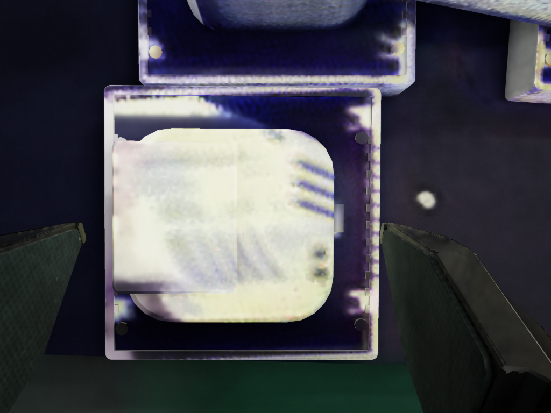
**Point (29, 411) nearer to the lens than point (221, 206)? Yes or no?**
No

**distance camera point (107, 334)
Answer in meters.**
0.130 meters

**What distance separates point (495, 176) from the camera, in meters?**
0.147 meters

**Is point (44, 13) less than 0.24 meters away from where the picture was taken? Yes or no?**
Yes

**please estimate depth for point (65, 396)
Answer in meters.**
0.174 meters

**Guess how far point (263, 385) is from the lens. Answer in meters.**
0.175 meters

